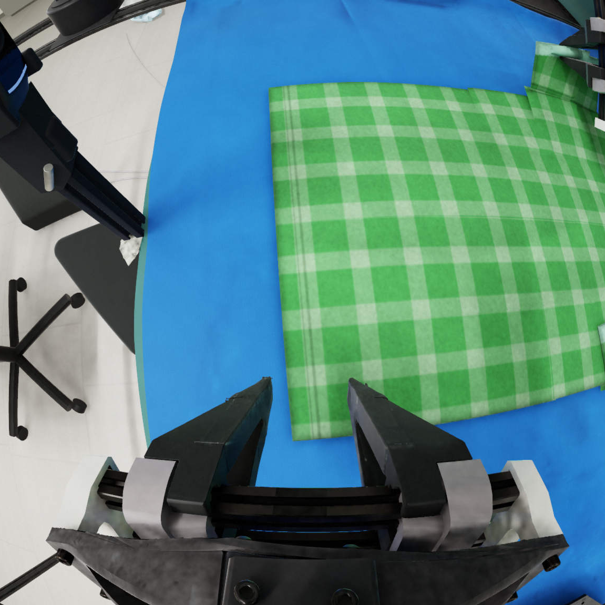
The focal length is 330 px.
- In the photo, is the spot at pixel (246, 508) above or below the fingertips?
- In the photo, the spot at pixel (246, 508) is below the fingertips.
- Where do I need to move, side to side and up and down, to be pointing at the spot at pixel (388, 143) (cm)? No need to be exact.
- Roughly 7 cm to the right and 12 cm up.
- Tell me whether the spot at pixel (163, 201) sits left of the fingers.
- yes
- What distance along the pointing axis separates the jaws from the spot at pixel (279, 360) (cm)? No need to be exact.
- The spot at pixel (279, 360) is 6 cm ahead.
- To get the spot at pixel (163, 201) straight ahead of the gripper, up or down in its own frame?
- In the gripper frame, the vertical direction toward the spot at pixel (163, 201) is up.
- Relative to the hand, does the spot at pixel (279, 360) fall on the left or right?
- left
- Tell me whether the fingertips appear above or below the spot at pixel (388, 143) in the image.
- The fingertips appear below the spot at pixel (388, 143) in the image.
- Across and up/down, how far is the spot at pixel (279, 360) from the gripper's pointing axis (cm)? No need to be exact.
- To center the spot at pixel (279, 360) on the tool axis, the gripper moves 2 cm to the left and 3 cm down.
